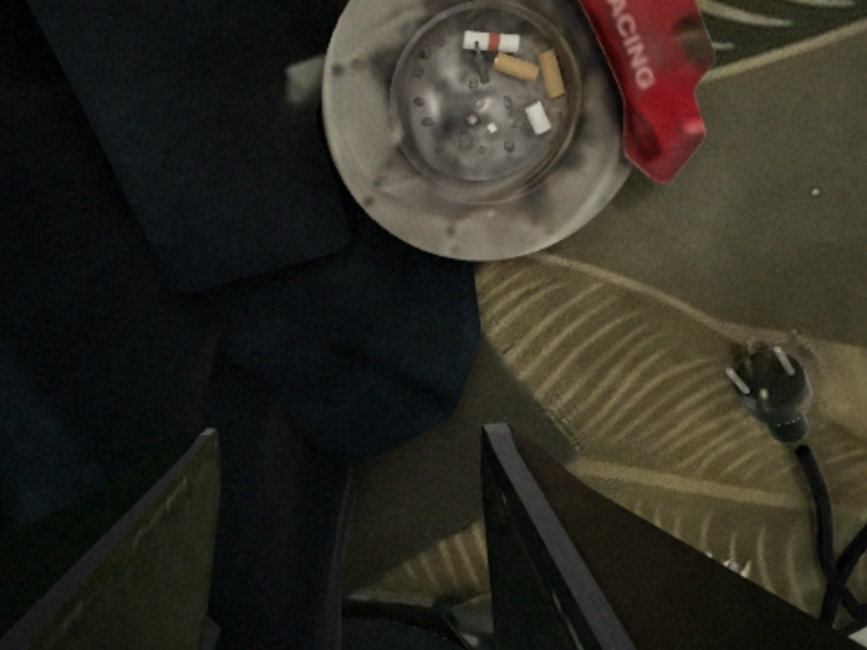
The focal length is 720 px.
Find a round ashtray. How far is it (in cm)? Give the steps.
Pixel: (643, 58)
Opposite edges: (321, 93), (695, 93)
Span in pixels = 695 - 321 = 374 px
Physical span: about 15.6 cm
Depth = focal length * physical span / span in pixels = 720 * 15.6 / 374 = 30.0 cm
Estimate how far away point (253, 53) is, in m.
0.320
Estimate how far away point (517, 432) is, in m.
0.113
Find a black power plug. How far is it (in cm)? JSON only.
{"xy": [768, 383], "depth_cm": 36.4}
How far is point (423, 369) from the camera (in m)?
0.385
